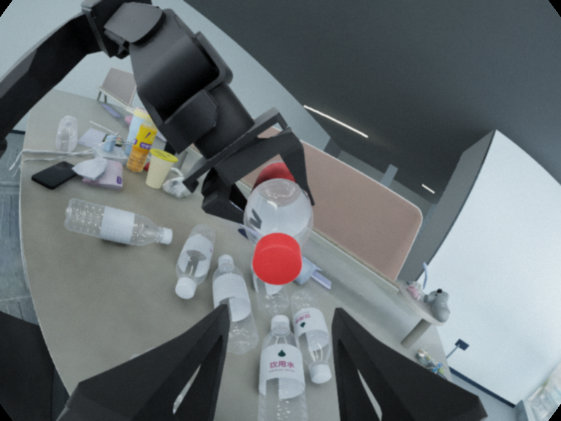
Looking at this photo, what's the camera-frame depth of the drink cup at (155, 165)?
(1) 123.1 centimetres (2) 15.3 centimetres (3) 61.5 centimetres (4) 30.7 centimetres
3
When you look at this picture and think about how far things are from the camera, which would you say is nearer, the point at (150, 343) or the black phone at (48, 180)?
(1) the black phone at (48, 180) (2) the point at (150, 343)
2
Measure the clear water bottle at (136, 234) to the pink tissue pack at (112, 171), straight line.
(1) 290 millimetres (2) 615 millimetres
1
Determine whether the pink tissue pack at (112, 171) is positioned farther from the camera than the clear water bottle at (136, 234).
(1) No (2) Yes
2
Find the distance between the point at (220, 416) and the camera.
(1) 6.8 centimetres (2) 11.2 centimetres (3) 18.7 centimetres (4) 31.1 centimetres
3
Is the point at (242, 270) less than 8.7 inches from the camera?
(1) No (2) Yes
1
